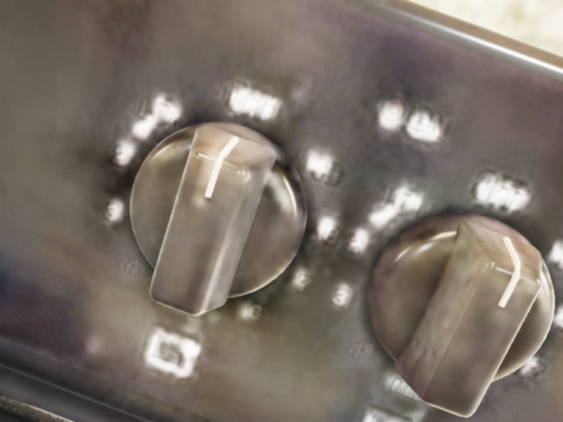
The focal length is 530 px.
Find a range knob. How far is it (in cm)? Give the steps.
Position in the image: (449, 272)
Opposite edges: (394, 364), (524, 237)
Size in pixels = sqrt((524 - 394)^2 + (364 - 237)^2) = 182 px
True size: about 5.0 cm
Distance from the camera = focal length * true size / size in pixels = 530 * 5.0 / 182 = 14.6 cm
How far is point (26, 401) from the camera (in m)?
0.23
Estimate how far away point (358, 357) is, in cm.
16.4
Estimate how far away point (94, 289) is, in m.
0.17
